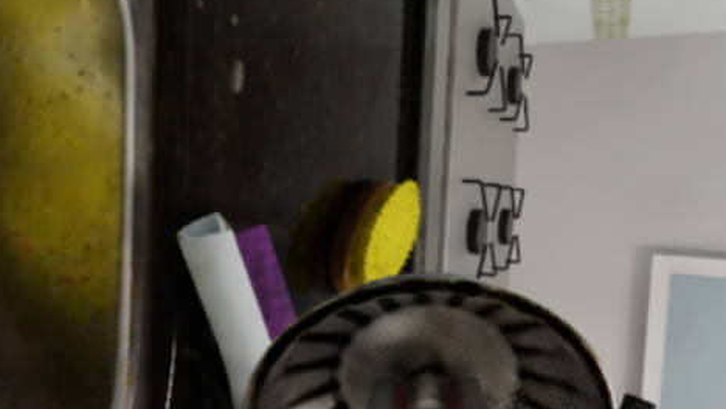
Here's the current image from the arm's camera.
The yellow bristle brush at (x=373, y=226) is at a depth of 44.4 cm.
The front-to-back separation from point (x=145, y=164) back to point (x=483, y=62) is 54.3 cm.
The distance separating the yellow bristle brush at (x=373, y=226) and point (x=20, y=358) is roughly 23.5 cm.
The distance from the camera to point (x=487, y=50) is 83.7 cm.
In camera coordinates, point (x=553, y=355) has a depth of 13.0 cm.
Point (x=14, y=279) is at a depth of 32.1 cm.
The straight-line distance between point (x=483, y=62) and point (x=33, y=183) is 66.3 cm.
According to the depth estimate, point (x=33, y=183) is 31.5 cm from the camera.
